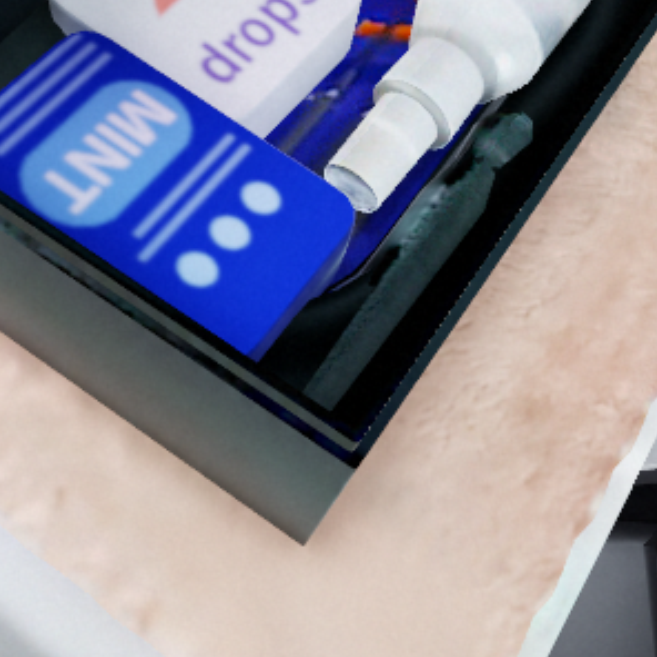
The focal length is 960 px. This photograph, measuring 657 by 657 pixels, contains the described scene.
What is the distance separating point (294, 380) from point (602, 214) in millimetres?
120

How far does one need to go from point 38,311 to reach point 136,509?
0.055 metres

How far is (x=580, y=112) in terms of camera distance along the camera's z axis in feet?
0.566

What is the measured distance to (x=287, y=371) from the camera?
0.181m

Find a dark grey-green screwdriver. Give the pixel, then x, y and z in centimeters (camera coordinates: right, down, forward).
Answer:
(433, 245), at (2.1, -1.7, 19.2)

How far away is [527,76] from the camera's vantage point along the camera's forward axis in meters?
0.204

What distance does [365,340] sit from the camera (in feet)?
0.604

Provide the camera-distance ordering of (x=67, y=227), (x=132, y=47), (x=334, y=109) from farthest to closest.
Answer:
1. (x=334, y=109)
2. (x=132, y=47)
3. (x=67, y=227)

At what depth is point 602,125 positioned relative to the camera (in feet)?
0.881

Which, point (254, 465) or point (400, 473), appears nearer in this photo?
point (254, 465)

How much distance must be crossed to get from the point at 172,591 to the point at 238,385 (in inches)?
3.15

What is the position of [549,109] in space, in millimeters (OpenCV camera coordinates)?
(49, -48, 208)

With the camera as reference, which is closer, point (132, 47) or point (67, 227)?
point (67, 227)

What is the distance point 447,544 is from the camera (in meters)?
0.225

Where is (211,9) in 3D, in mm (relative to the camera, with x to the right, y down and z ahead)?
(-24, -66, 197)

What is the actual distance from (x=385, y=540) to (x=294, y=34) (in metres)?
0.115

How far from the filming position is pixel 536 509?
0.757 feet

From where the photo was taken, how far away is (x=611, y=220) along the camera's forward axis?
0.259 m
